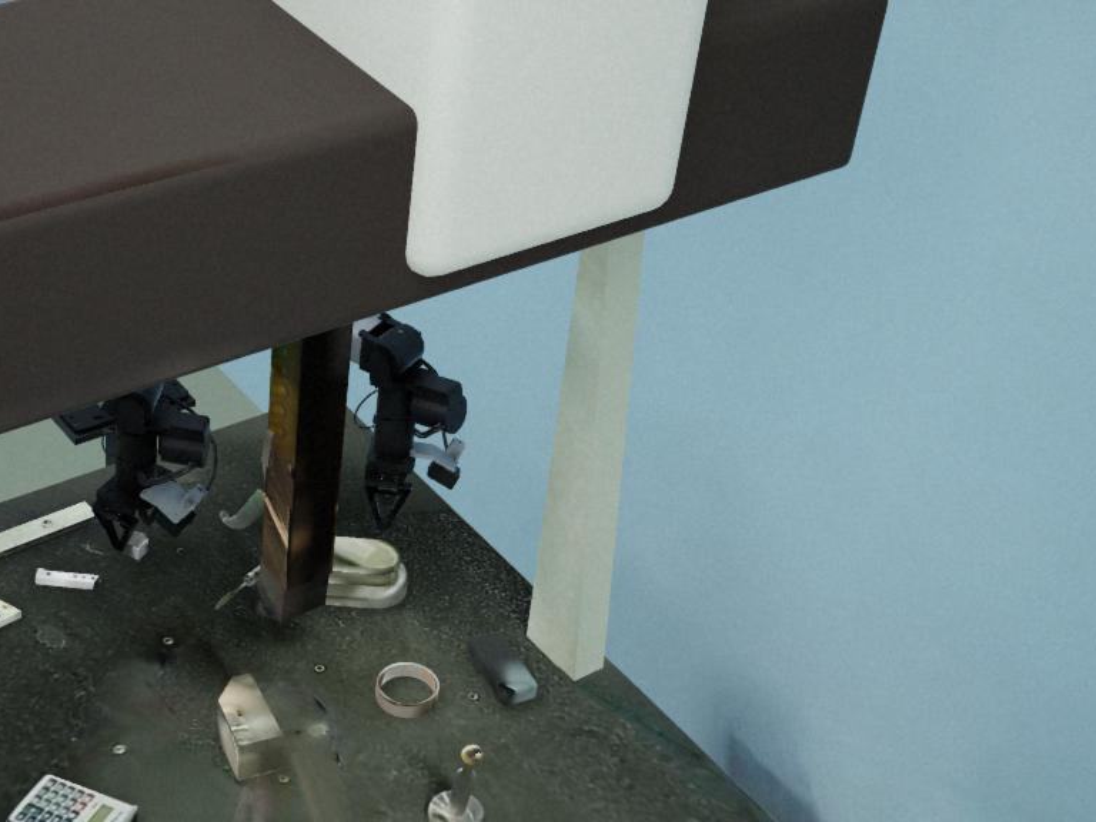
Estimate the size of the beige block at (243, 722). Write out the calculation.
Actual span ≈ 12.7 cm
Edge pixels: (226, 685), (267, 773)
Span in pixels = √((267 − 226)² + (773 − 685)²) = 97 px
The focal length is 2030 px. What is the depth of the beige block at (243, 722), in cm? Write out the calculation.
Distance = focal length × actual span / span in pixels = 2030 × 12.7 / 97 = 265.8 cm
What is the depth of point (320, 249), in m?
1.848
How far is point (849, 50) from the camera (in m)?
2.185
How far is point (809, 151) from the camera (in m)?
2.239
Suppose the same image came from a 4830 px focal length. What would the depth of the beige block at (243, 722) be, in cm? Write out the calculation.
Distance = focal length × actual span / span in pixels = 4830 × 12.7 / 97 = 632.4 cm
